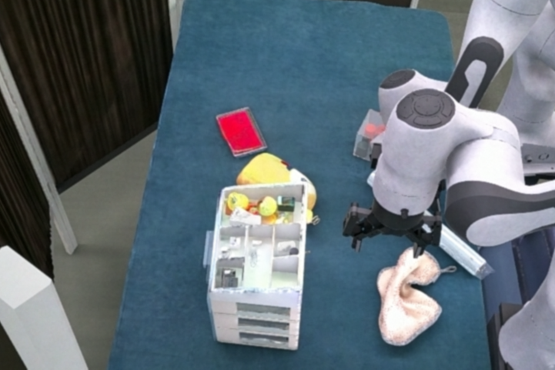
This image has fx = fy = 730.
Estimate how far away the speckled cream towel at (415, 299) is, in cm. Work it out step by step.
Real size ≈ 13.2 cm
Endpoints: (377, 286), (441, 308)
Size in the image = √((441 - 377)² + (308 - 286)²) = 68 px
Distance = focal length × real size / size in the image = 730 × 13.2 / 68 = 141.7 cm
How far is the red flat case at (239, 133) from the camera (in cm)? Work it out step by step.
Real size ≈ 8.3 cm
Endpoints: (225, 140), (257, 125)
Size in the image = √((257 - 225)² + (140 - 125)²) = 35 px
Distance = focal length × real size / size in the image = 730 × 8.3 / 35 = 173.1 cm
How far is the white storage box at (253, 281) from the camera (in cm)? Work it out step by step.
Real size ≈ 29.9 cm
Endpoints: (246, 344), (264, 183)
Size in the image = √((264 - 246)² + (344 - 183)²) = 162 px
Distance = focal length × real size / size in the image = 730 × 29.9 / 162 = 134.7 cm
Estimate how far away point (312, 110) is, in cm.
172.7
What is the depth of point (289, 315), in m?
1.244
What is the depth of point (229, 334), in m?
1.322
